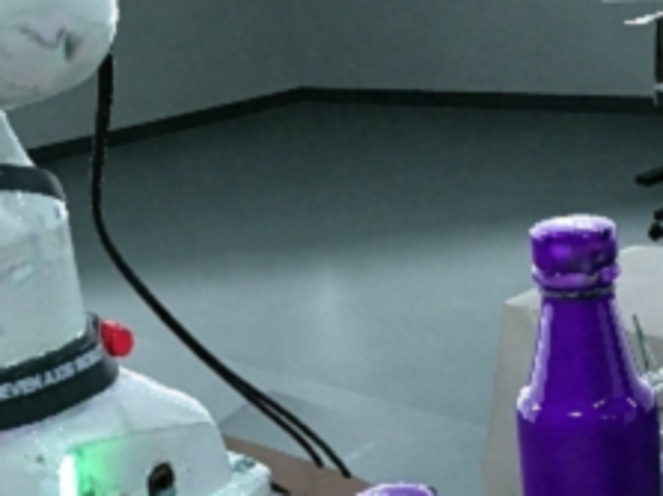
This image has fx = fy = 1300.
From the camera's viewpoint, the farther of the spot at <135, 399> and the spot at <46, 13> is the spot at <135, 399>.
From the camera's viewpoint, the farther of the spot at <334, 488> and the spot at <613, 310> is the spot at <334, 488>.
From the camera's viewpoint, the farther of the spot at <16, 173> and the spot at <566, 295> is the spot at <16, 173>.
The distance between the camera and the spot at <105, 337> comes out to seven hundred ninety-two millimetres.
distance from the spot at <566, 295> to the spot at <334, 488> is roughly four hundred eighty-four millimetres
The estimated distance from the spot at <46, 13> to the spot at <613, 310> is three hundred thirty-eight millimetres.
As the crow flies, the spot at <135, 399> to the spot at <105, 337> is forty-two millimetres.
